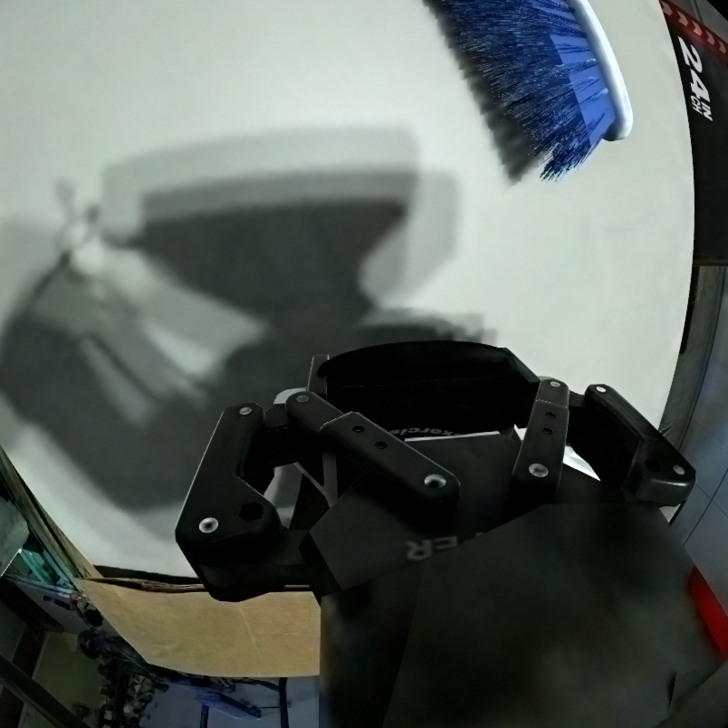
Query: Out of point (180, 100) and point (514, 158), which one is the farther away?
Result: point (514, 158)
Query: What depth would a depth sensor at the camera report for point (232, 288), in centimeters? A rough figure will do.
Result: 18
Query: Give me the depth of point (356, 475). Answer in centimeters. A rough figure will do.
Result: 10
Query: Can you tell if point (468, 83) is more than 8 centimetres away from the camera?
Result: Yes
Query: What depth does the camera see point (485, 455) at, in centimeters? A rough figure will do.
Result: 9
Query: how far away is point (356, 475) from point (468, 83)
Answer in centimeters. A rough figure will do.
Result: 20
Query: Estimate the distance between the camera and point (68, 100). Answer in centimeters. A rough figure will do.
Result: 11
